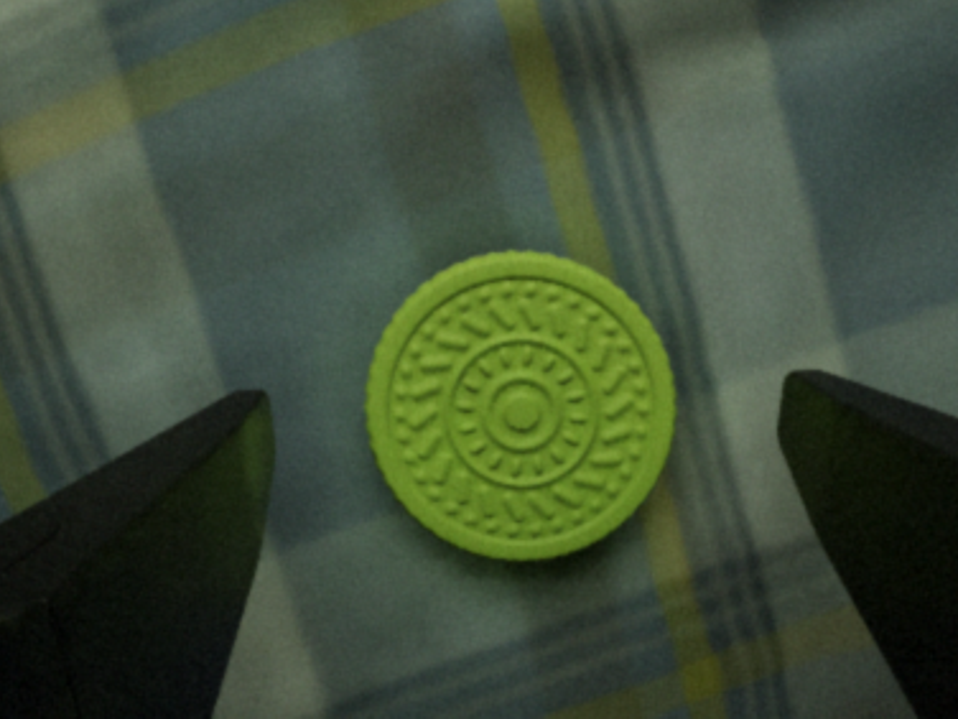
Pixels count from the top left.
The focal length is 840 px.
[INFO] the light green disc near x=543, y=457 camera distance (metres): 0.119
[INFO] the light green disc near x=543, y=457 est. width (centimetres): 4.4
